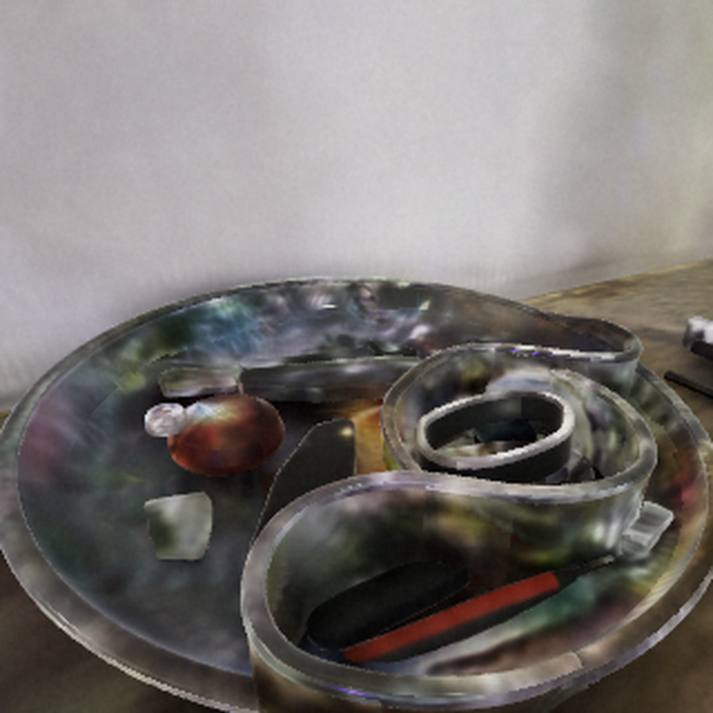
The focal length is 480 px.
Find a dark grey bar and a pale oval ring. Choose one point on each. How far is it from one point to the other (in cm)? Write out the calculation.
Dark grey bar: pixel (337, 620), depth ≈ 12.8 cm
Pale oval ring: pixel (533, 469), depth ≈ 18.0 cm
Offset across the image ≈ 7.1 cm
Depth offset = 18.0 − 12.8 = 5.2 cm
Total distance = √(offset across the image² + depth offset²) = √(7.1² + 5.2²) = 8.8 cm
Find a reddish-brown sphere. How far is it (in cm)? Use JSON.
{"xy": [226, 420], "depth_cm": 19.1}
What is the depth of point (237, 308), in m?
0.294
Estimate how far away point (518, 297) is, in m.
0.471
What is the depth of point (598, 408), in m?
0.210
